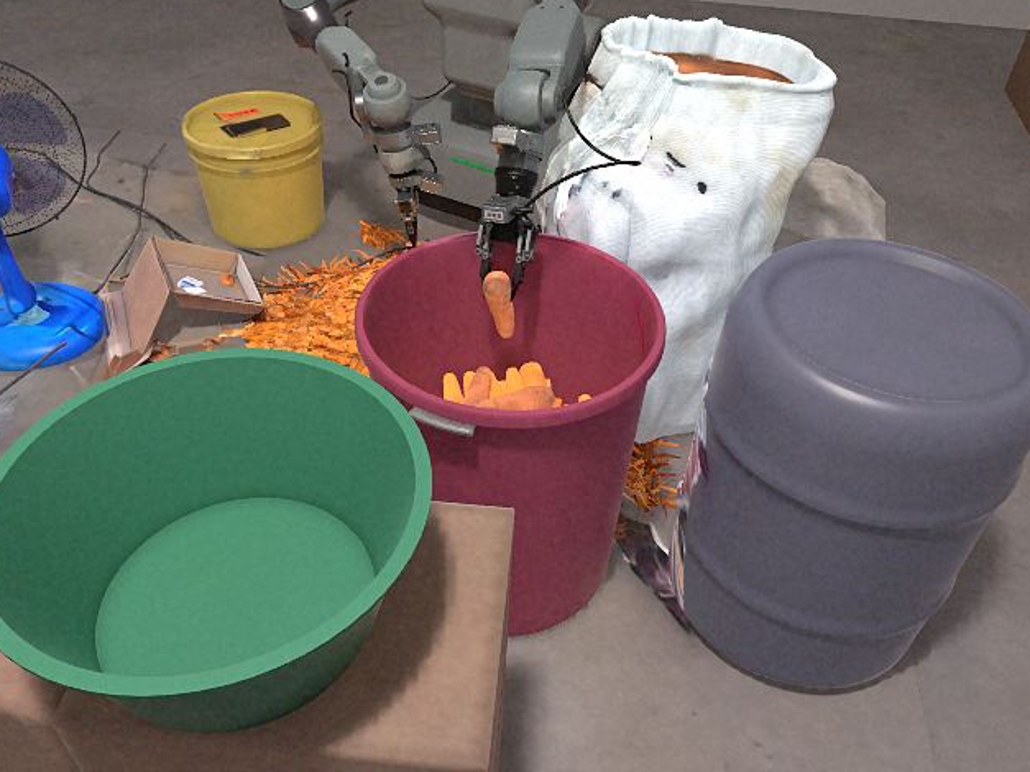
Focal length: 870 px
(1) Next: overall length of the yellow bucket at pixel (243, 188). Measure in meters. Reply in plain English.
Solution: Somewhere around 0.44 metres.
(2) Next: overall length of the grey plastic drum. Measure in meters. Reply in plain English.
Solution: Somewhere around 0.69 metres.
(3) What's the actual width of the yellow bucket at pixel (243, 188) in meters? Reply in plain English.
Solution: Just about 0.31 metres.
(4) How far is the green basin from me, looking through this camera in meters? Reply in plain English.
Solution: About 0.94 metres.
